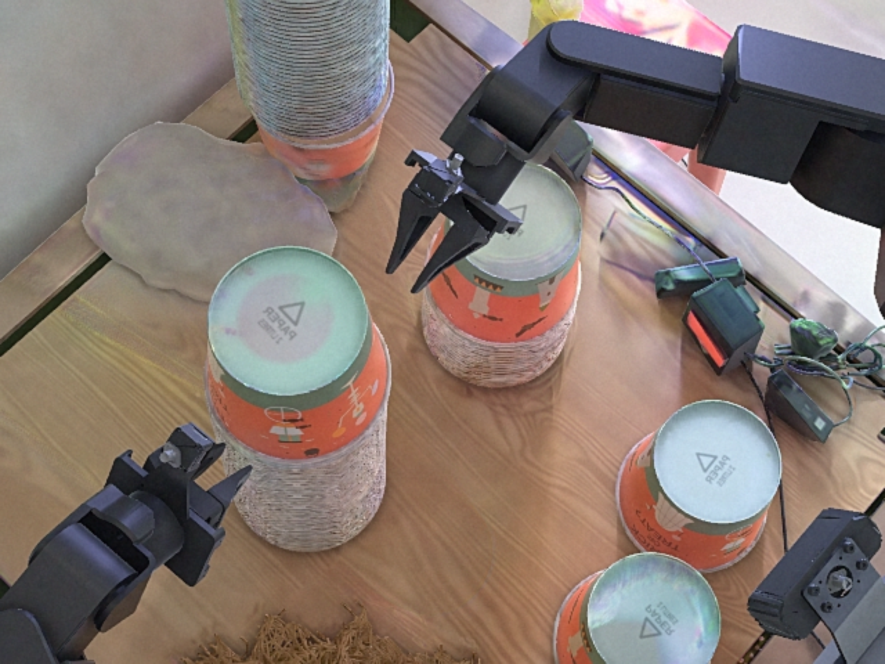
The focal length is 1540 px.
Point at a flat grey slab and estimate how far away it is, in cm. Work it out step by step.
Location: (201, 209)
Opposite edges: (87, 185), (333, 248)
Size in pixels = sqrt((333 - 87)**2 + (248 - 185)**2) = 254 px
True size ~ 28.2 cm
Distance from the camera = focal length * true size / size in pixels = 1540 * 28.2 / 254 = 171.0 cm
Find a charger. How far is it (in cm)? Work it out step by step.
Location: (733, 309)
Opposite edges: (696, 342), (756, 304)
Size in pixels = sqrt((756 - 696)**2 + (342 - 304)**2) = 71 px
True size ~ 8.1 cm
Distance from the camera = focal length * true size / size in pixels = 1540 * 8.1 / 71 = 175.7 cm
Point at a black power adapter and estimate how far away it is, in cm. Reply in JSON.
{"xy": [797, 414], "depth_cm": 166.7}
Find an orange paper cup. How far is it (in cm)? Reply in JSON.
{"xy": [329, 352], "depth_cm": 123.2}
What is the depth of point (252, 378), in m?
1.223
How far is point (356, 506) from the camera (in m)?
1.536
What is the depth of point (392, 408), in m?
1.680
